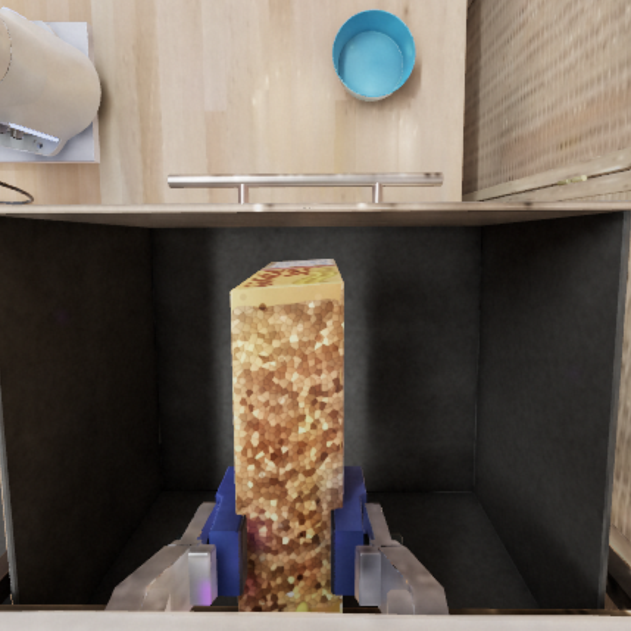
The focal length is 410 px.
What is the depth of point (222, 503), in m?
0.131
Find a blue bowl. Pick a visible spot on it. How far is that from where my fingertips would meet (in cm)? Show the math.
Where the fingertips would meet: at (295, 489), depth ≈ 15.5 cm
Blue bowl: at (362, 46), depth ≈ 61.7 cm
Ahead = object depth − fingertip depth = 61.7 − 15.5 = 46.2 cm
Right of the fingertips ≈ 6.9 cm
Down from the fingertips ≈ -42.5 cm
Distance = √(ahead² + right² + down²) = √(46.2² + 6.9² + (-42.5)²) = 63.2 cm
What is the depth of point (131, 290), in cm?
36.5
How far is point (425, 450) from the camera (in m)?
0.420
